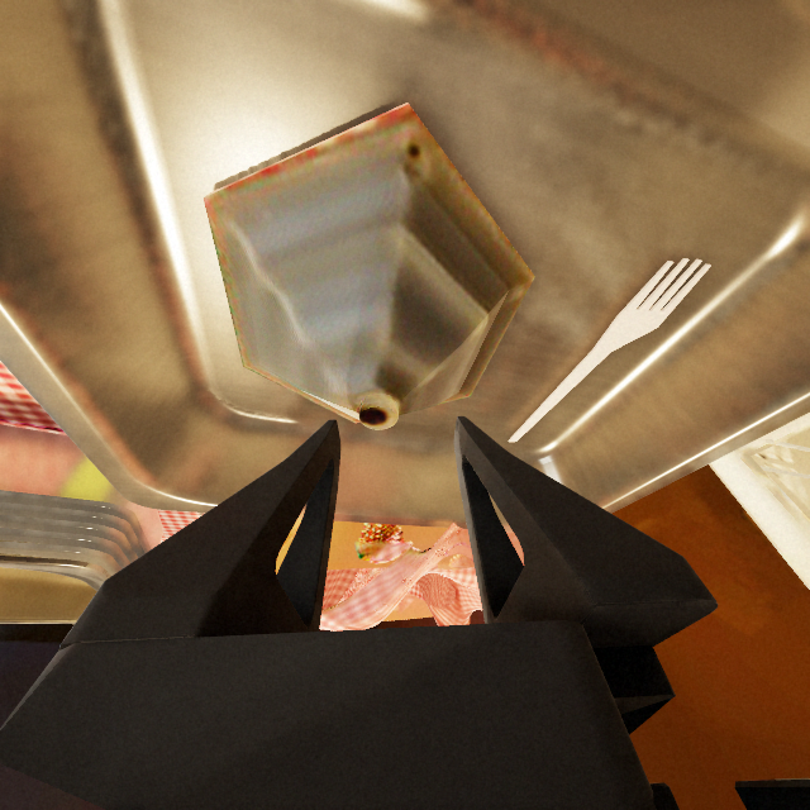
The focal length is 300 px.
[INFO] the hexagonal ornament located at (358, 223) width estimate (millimeters): 135
[INFO] distance camera to the hexagonal ornament located at (358, 223) (millimeters): 109
